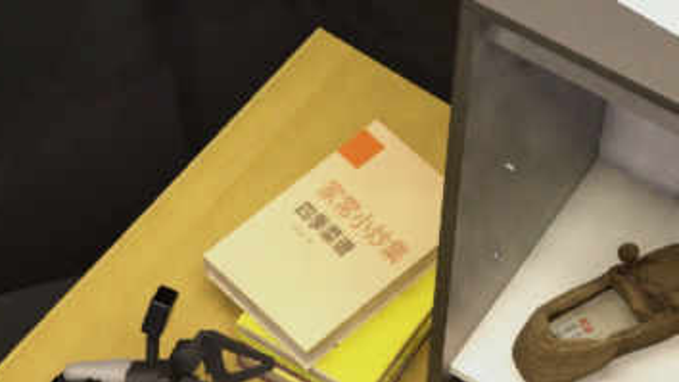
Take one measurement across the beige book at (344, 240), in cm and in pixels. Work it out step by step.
Physical size ≈ 27.1 cm
Edges: (251, 316), (432, 169)
Apparent size = √((432 − 251)² + (316 − 169)²) = 233 px
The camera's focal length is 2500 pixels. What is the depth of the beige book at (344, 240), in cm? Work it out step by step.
Depth = focal length × physical size / apparent size = 2500 × 27.1 / 233 = 290.8 cm
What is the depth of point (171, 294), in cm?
263.7
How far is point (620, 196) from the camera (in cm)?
256.2
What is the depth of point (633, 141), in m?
2.521
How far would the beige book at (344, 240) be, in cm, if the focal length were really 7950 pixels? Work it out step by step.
Depth = focal length × physical size / apparent size = 7950 × 27.1 / 233 = 924.7 cm
